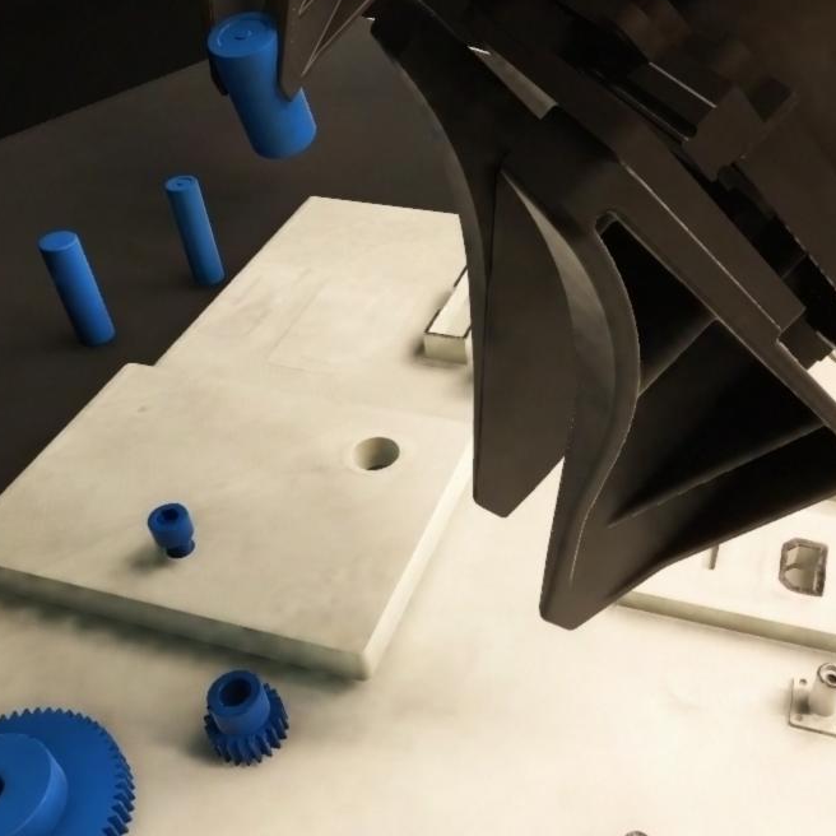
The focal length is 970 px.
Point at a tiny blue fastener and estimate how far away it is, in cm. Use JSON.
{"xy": [166, 521], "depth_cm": 31.0}
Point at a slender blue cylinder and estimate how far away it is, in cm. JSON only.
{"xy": [189, 198], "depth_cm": 43.2}
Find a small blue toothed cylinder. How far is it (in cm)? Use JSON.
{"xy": [242, 734], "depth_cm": 26.7}
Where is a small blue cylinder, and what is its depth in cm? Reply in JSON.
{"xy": [70, 268], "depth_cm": 40.5}
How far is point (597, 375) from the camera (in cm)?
16.4
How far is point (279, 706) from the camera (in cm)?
27.4
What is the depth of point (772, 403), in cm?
18.5
